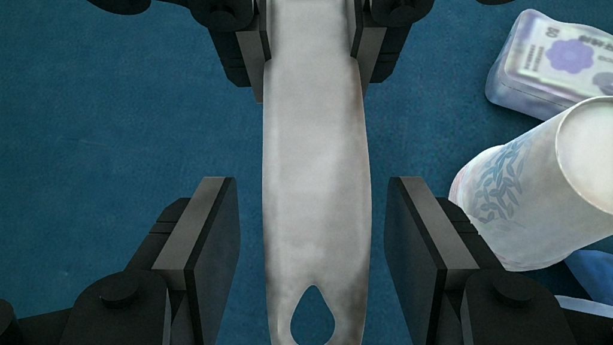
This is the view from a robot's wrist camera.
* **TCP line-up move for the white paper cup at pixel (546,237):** 110 millimeters right, then 57 millimeters down
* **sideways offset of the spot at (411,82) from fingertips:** 71 millimeters right
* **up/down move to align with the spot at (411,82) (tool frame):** 12 millimeters down
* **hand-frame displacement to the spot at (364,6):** 11 millimeters right, then 46 millimeters up, then 11 millimeters forward
